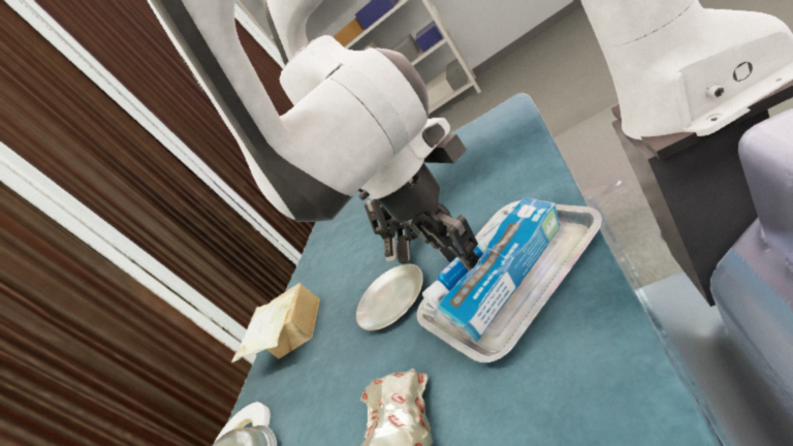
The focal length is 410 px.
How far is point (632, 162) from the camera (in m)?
0.685
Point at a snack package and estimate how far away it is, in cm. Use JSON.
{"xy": [410, 424], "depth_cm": 43.1}
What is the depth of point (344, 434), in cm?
52.8
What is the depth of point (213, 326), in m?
0.879
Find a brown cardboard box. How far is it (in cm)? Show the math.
Location: (309, 303)
Edge pixels: (284, 355), (298, 283)
Apparent size = sqrt((298 - 284)^2 + (355 - 283)^2) = 73 px
Real size ≈ 13.7 cm
Depth = focal length * real size / apparent size = 410 * 13.7 / 73 = 76.9 cm
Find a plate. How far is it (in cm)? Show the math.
Location: (388, 299)
Edge pixels: (359, 327), (419, 267)
Apparent size = sqrt((419 - 359)^2 + (327 - 267)^2) = 85 px
Real size ≈ 13.8 cm
Depth = focal length * real size / apparent size = 410 * 13.8 / 85 = 66.6 cm
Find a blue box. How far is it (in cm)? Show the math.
Location: (514, 235)
Edge pixels: (454, 327), (548, 201)
Apparent size = sqrt((548 - 454)^2 + (327 - 201)^2) = 157 px
Real size ≈ 20.7 cm
Depth = focal length * real size / apparent size = 410 * 20.7 / 157 = 54.1 cm
